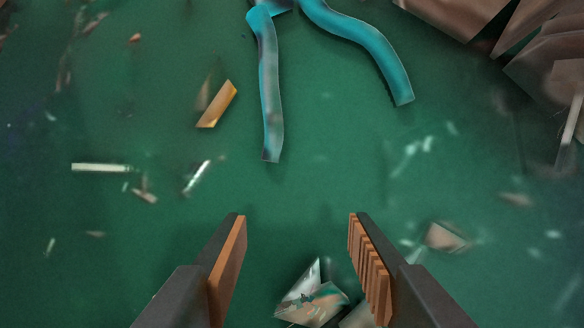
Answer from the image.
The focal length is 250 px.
the scrap at column 309, row 279 to pixel column 68, row 308 straight line (inches) = 6
measured distance pixel column 160, row 105 to pixel column 224, row 118 (inches) = 2
estimated depth of the scrap at column 309, row 279 (inches) = 6
distance between pixel column 433, row 19 and pixel column 332, row 124 (inches) = 4
